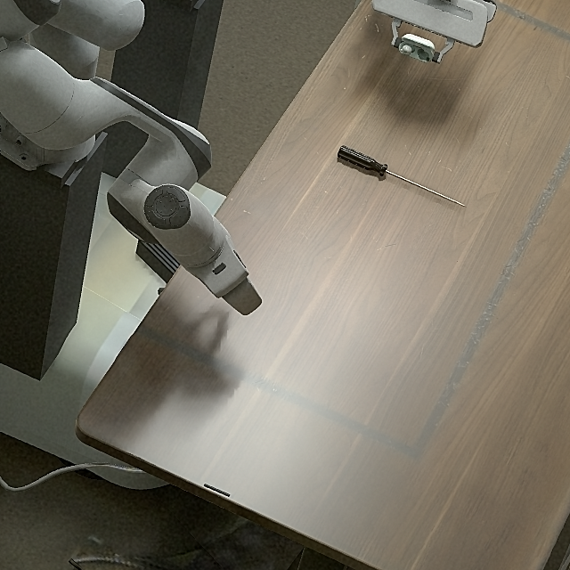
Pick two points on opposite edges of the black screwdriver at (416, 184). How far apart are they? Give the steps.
Actual size ≈ 23.8 cm
Opposite edges: (338, 150), (466, 206)
Size in pixels = sqrt((466 - 338)^2 + (206 - 150)^2) = 140 px
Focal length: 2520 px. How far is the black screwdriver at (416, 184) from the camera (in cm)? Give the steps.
Distance from the camera = focal length * actual size / size in pixels = 2520 * 23.8 / 140 = 428.4 cm
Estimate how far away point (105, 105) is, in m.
3.682
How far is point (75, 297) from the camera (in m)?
4.506
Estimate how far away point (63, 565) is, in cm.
469.8
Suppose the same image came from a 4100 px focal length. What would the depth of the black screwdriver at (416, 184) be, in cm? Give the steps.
Distance from the camera = focal length * actual size / size in pixels = 4100 * 23.8 / 140 = 697.0 cm
